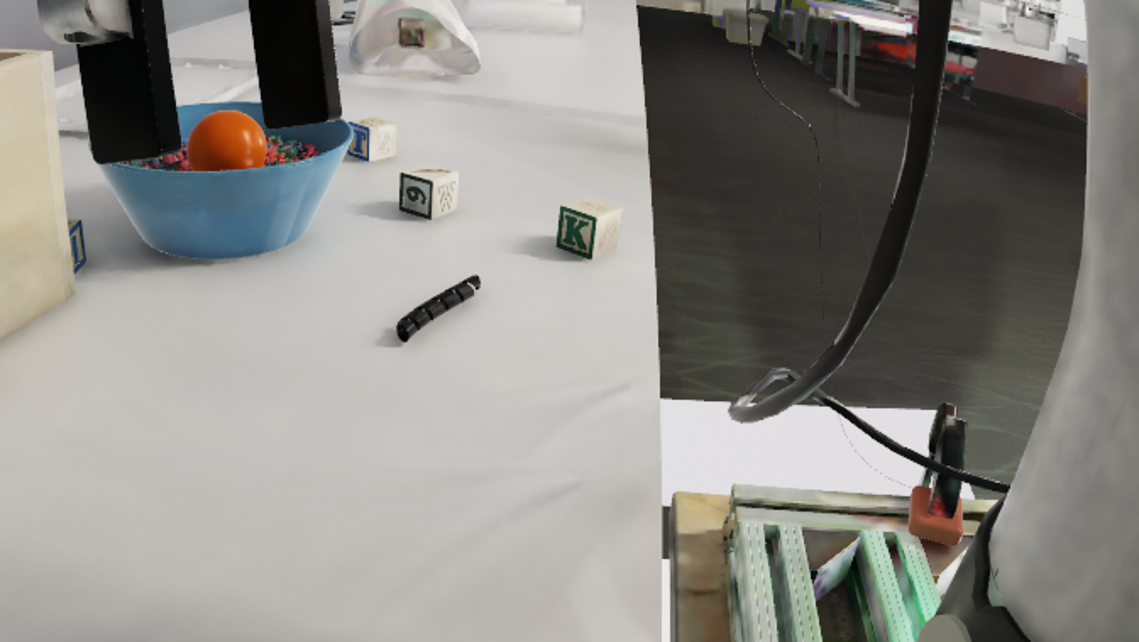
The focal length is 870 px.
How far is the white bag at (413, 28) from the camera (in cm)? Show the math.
Actual span ≈ 15.0 cm
Edges: (350, 28), (467, 28)
Apparent span = 467 - 350 = 117 px
Distance = focal length * actual span / apparent span = 870 * 15.0 / 117 = 111.5 cm
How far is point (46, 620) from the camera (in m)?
0.25
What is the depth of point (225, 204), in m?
0.49
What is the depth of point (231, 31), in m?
1.38
